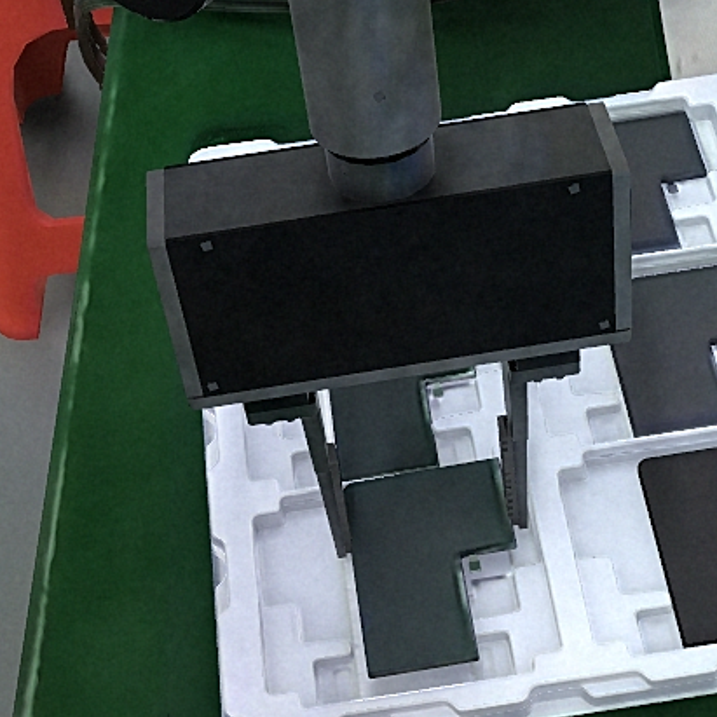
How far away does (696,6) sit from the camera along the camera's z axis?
2.866 feet

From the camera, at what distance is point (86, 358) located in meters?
0.775

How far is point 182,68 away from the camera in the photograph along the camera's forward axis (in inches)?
34.89

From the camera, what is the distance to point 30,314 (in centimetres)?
171.2

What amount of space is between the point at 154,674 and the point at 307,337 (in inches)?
7.08

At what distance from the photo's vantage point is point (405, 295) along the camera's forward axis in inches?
22.25

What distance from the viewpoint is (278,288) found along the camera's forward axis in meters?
0.557

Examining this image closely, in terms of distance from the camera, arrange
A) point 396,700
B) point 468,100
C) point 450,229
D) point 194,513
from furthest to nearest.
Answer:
point 468,100 → point 194,513 → point 396,700 → point 450,229

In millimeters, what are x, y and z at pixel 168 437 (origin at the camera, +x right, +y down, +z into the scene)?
(-85, 35, 743)

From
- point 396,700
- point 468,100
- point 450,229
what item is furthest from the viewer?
point 468,100

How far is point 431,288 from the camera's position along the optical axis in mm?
564

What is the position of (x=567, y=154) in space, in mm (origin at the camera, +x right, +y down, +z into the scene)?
(70, -68, 549)

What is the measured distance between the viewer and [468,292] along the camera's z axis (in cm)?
56.7

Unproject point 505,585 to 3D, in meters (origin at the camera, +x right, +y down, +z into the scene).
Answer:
(0.060, 0.092, 0.675)

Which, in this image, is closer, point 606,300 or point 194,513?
point 606,300

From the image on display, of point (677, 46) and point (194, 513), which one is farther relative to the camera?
point (677, 46)

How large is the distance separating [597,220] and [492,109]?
0.304 meters

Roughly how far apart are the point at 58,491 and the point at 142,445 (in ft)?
0.136

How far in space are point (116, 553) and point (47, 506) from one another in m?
0.041

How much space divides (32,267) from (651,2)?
36.53 inches

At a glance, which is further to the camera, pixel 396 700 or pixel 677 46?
pixel 677 46

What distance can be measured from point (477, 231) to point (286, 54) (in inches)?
14.34

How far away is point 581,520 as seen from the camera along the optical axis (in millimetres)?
690
